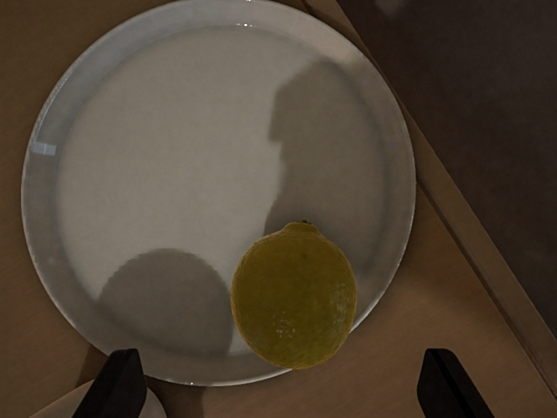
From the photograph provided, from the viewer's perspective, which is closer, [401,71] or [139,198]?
[139,198]

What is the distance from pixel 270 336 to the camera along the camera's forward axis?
0.14 metres

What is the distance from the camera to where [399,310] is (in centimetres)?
21.5

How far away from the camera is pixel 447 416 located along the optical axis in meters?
0.08

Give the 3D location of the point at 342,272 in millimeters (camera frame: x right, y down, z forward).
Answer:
(32, 31, 151)

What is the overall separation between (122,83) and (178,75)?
0.135ft

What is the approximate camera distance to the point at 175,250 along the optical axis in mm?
213

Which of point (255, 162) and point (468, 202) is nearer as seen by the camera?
point (255, 162)

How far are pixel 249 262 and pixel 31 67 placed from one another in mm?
235

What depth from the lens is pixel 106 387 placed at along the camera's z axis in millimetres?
78

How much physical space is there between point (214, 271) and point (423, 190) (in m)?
0.16

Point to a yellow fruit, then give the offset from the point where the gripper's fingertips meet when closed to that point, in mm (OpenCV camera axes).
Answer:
[305,311], offset (12, 1, 31)

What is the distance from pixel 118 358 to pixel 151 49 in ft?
0.71

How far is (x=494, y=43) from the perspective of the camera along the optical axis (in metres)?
0.25

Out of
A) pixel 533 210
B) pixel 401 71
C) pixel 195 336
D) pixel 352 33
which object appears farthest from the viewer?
pixel 401 71

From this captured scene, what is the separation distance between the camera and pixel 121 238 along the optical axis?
215 mm

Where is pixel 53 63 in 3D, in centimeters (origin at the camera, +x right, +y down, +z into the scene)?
(-17.3, -11.2, 23.6)

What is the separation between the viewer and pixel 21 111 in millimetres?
233
